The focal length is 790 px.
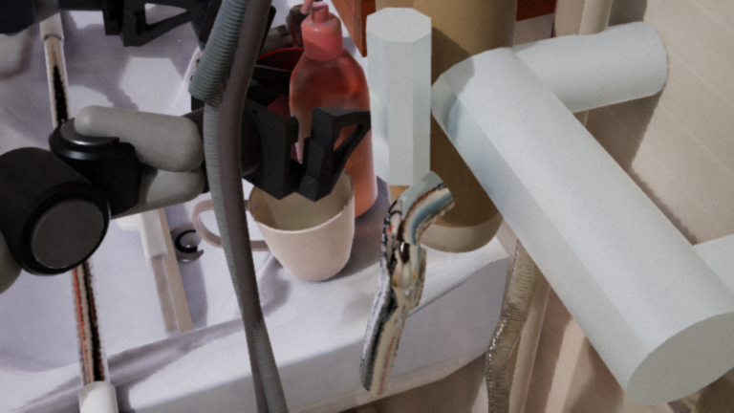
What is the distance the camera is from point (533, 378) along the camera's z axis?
60.5cm

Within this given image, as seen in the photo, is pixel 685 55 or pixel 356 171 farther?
pixel 356 171

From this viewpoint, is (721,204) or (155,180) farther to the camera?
(155,180)

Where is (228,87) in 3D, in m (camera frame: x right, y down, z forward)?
(-0.068, -0.059, 0.391)

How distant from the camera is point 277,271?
68.7 centimetres

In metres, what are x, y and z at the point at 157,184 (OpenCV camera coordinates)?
(-0.143, -0.015, 0.537)

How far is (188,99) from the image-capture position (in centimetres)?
94.4

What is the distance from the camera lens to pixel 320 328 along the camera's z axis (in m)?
0.606

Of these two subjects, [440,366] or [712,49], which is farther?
[440,366]

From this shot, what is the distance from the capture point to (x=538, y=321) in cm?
50.4

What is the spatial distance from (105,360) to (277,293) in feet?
0.515

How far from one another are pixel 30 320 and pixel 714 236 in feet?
1.936

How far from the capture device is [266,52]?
747mm

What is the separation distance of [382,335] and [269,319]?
30.4 centimetres

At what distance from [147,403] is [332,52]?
11.55 inches

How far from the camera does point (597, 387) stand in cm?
50.6

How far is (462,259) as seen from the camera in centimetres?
60.0
